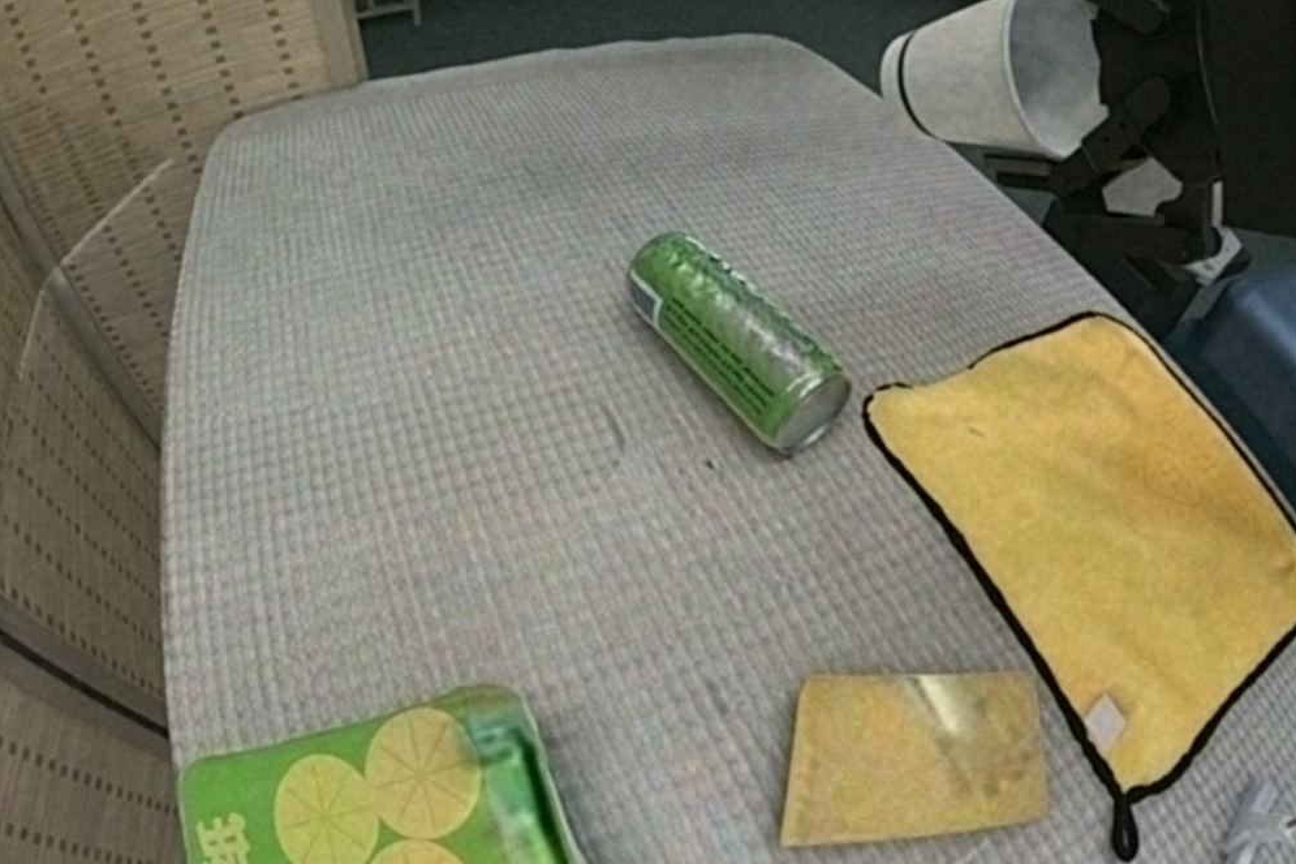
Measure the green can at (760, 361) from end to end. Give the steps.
Actual span ≈ 14.7 cm
Edge pixels: (644, 245), (827, 428)
Span in the image = √((827 − 644)² + (428 − 245)²) = 259 px
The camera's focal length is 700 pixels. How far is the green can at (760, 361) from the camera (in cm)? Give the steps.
Distance = focal length × actual span ÷ span in the image = 700 × 14.7 ÷ 259 = 39.7 cm
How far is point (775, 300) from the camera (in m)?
0.455
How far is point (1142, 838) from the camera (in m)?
0.222
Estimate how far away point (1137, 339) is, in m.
0.444
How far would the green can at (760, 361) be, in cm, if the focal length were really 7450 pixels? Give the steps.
Distance = focal length × actual span ÷ span in the image = 7450 × 14.7 ÷ 259 = 422.8 cm
